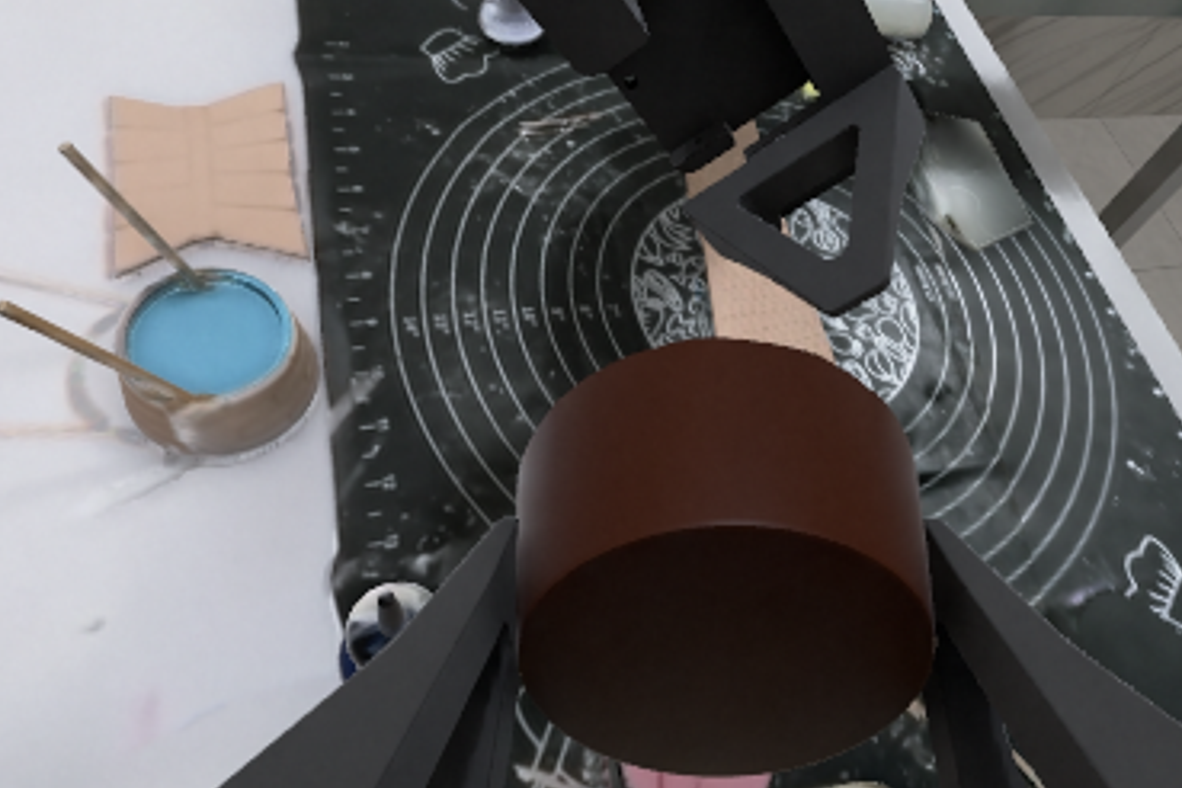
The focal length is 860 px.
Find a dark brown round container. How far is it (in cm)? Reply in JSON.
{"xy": [677, 632], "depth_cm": 10.9}
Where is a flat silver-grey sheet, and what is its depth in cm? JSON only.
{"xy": [962, 187], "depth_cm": 47.9}
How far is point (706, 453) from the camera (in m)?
0.10
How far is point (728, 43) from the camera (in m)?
0.24
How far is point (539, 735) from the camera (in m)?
0.30
